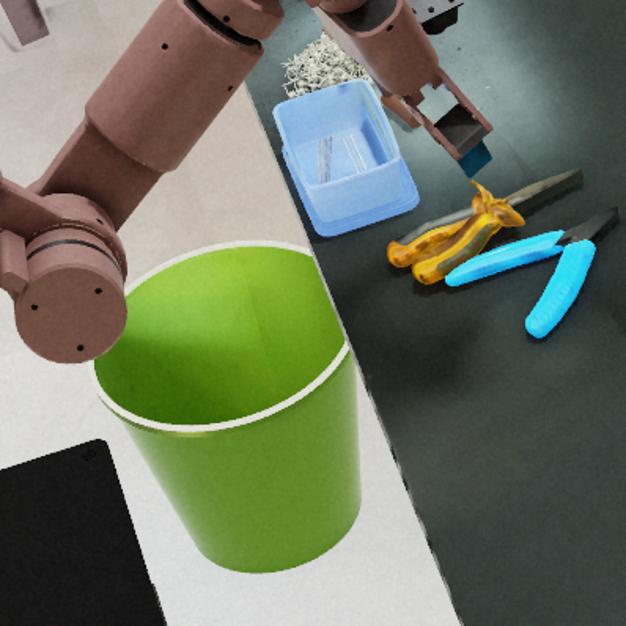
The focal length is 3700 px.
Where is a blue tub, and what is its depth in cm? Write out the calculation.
Position in the image: (360, 107)
Edge pixels: (293, 166), (393, 133)
Apparent size = √((393 - 293)² + (166 - 133)²) = 105 px
Real size ≈ 7.4 cm
Distance = focal length × real size / apparent size = 3700 × 7.4 / 105 = 260.8 cm
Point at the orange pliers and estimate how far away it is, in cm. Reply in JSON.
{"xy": [466, 235], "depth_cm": 252.2}
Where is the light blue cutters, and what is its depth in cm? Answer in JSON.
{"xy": [556, 293], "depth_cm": 246.0}
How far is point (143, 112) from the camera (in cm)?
219.2
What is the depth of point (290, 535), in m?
3.50
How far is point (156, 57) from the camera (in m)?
2.19
